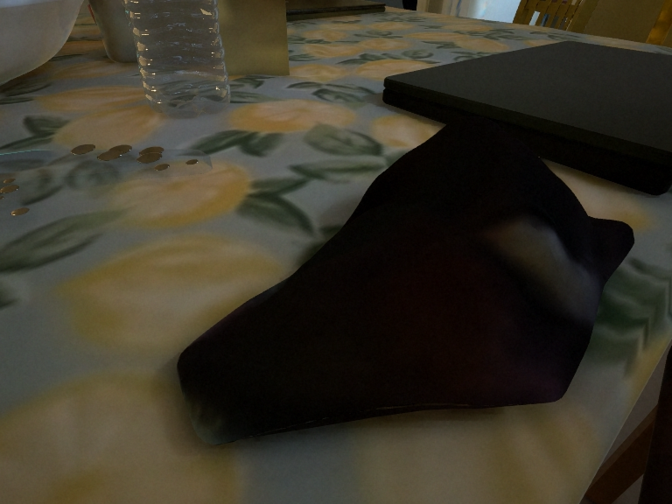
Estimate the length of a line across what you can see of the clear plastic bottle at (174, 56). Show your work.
True size ≈ 6.0 cm
Edge pixels: (137, 62), (224, 49)
Apparent size = √((224 − 137)² + (62 − 49)²) = 88 px
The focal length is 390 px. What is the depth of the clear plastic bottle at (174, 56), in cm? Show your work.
Depth = focal length × true size / apparent size = 390 × 6.0 / 88 = 26.6 cm
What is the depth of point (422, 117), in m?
0.306
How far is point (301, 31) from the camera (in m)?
0.594
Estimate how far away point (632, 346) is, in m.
0.132
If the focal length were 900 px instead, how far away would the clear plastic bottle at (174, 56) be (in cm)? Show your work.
Depth = focal length × true size / apparent size = 900 × 6.0 / 88 = 61.4 cm
